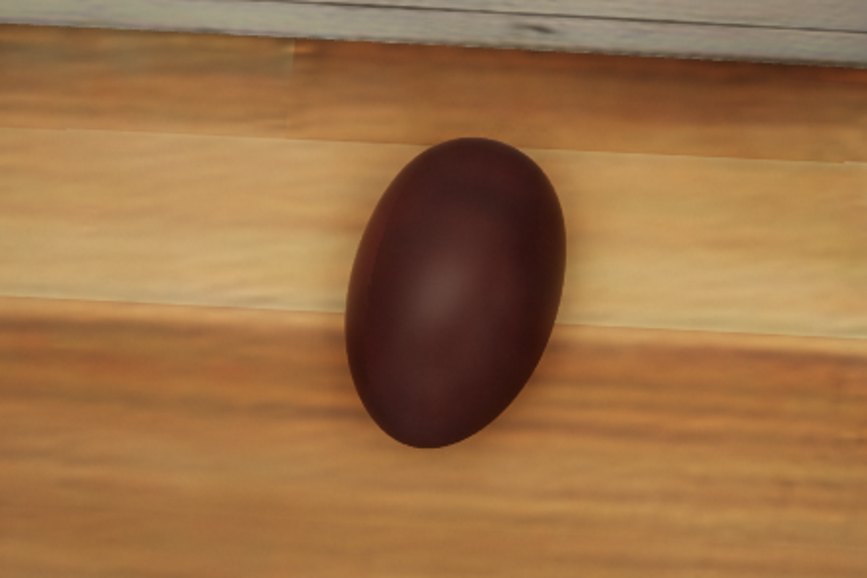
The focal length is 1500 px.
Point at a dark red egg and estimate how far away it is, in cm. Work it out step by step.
Pixel: (484, 319)
Edge pixels: (410, 446), (497, 141)
Apparent span = sqrt((497 - 410)**2 + (446 - 141)**2) = 317 px
Physical span ~ 4.8 cm
Distance = focal length * physical span / apparent span = 1500 * 4.8 / 317 = 22.7 cm
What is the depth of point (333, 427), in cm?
22.7
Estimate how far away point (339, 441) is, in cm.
22.6
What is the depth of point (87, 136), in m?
0.244
